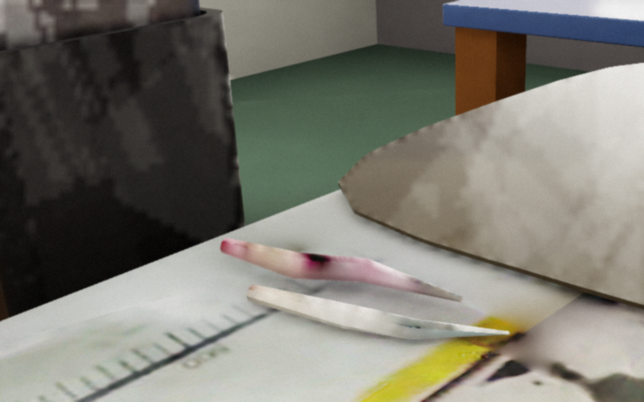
What distance separates the spot at (30, 294) from the camera?
A. 22.2cm
B. 65.6cm
C. 38.2cm
D. 12.9cm
Answer: C.
Given 30cm, is the thread snips seen at (316, 264) nearer the camera than that?
A. Yes
B. No
Answer: A.
In this image, is the spot at (630, 270) over 40cm away from the camera?
A. Yes
B. No
Answer: B.
Out of the spot at (115, 180) and the spot at (579, 146), which is closer in?
A. the spot at (579, 146)
B. the spot at (115, 180)
Answer: A.
